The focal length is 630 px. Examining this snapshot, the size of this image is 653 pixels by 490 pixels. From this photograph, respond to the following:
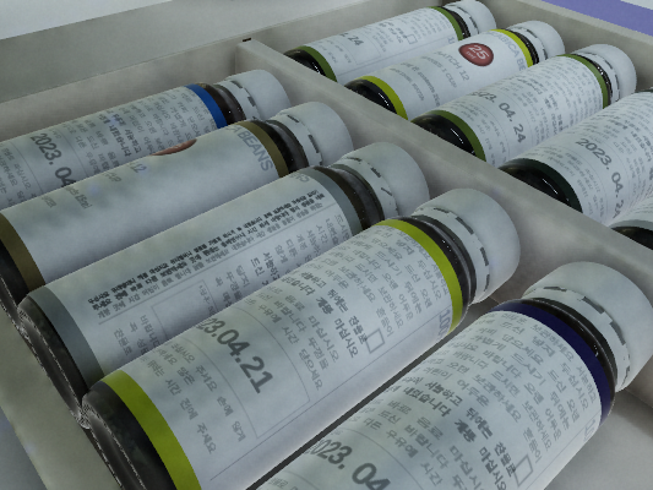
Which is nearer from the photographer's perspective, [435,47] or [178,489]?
[178,489]

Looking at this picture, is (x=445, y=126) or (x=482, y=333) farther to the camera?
(x=445, y=126)

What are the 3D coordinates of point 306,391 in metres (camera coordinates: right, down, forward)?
(-0.003, 0.021, 0.089)

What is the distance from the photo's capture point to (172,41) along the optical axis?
0.168m

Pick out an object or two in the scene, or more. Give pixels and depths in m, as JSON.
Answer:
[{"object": "white bottle", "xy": [264, 373], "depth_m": 0.086}]

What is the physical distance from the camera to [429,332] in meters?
0.104

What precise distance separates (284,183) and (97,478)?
6.4 centimetres

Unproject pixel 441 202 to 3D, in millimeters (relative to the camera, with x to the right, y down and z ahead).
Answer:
(22, -8, 118)

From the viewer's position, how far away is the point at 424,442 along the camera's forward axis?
2.98 inches

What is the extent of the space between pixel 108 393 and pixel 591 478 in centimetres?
7.5

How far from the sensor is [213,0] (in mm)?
192

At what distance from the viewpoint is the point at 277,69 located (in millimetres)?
160

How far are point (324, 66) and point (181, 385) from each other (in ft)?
0.353

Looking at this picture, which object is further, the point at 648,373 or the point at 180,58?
the point at 180,58

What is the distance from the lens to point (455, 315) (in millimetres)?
108

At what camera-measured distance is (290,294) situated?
95 millimetres

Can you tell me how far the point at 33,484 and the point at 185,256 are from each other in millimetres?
43

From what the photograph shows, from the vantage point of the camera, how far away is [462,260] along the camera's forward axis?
10.9cm
